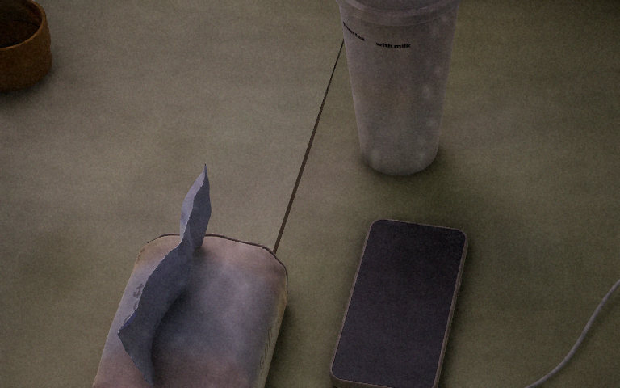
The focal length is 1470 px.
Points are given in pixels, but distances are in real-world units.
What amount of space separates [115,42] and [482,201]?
34.9 cm

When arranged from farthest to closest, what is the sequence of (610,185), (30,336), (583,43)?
(583,43) → (610,185) → (30,336)

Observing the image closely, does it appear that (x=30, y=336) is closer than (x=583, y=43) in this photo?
Yes

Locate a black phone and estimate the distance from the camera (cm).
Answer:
(411, 260), 102.8 cm

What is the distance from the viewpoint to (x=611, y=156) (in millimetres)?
1104

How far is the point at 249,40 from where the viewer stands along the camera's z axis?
121.6 centimetres

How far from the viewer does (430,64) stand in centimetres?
101.5

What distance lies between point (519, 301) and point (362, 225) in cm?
13.0

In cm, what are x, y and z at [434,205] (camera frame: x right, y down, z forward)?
(9.2, 0.9, 107.7)

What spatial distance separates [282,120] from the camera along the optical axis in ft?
3.765

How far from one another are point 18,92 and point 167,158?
151 millimetres

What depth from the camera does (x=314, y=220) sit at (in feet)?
3.519

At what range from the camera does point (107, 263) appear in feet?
3.451

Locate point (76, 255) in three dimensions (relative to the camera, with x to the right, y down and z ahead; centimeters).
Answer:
(-16.9, 4.4, 105.9)

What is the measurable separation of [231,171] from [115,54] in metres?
0.173

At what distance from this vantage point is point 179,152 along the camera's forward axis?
3.700 ft

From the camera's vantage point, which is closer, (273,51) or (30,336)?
(30,336)

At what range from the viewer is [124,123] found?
1153 millimetres
